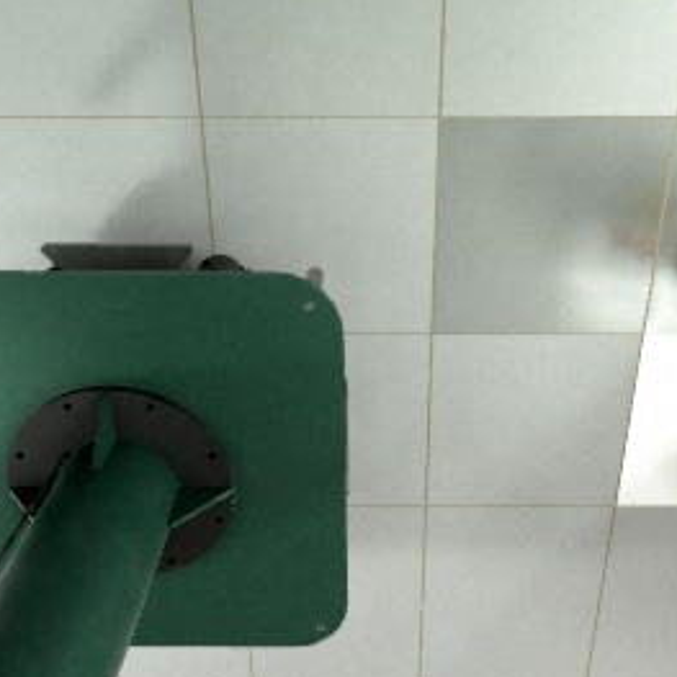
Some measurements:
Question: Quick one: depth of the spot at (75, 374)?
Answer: Approximately 34.4 inches.

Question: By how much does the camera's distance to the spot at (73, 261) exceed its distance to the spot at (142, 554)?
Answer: by 5.1 inches

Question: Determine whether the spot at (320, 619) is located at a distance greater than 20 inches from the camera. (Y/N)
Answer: Y.

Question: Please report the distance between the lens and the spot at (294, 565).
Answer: Close to 38.3 inches.

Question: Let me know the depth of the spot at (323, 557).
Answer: I'd say 38.0 inches.

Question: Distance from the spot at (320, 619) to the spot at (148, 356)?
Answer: It comes to 15.7 inches.

